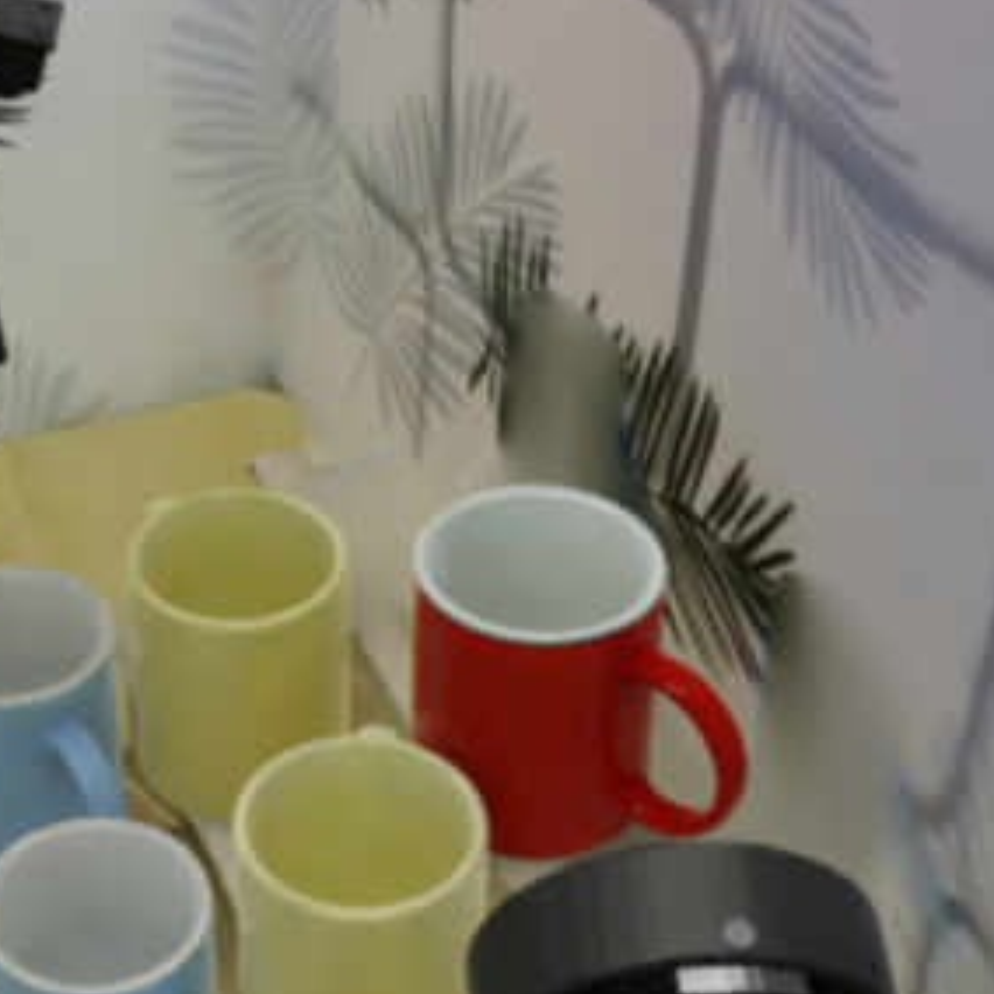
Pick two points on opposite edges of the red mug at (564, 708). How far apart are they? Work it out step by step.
True span ~ 12.1 cm
Edges: (473, 493), (618, 835)
Span in pixels = sqrt((618 - 473)**2 + (835 - 493)**2) = 371 px
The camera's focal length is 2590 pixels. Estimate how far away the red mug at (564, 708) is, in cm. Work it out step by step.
Distance = focal length * true span / span in pixels = 2590 * 12.1 / 371 = 84.5 cm
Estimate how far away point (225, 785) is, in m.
0.936
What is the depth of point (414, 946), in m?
0.790
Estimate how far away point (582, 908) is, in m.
0.331
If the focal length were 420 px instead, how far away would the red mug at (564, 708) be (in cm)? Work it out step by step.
Distance = focal length * true span / span in pixels = 420 * 12.1 / 371 = 13.7 cm
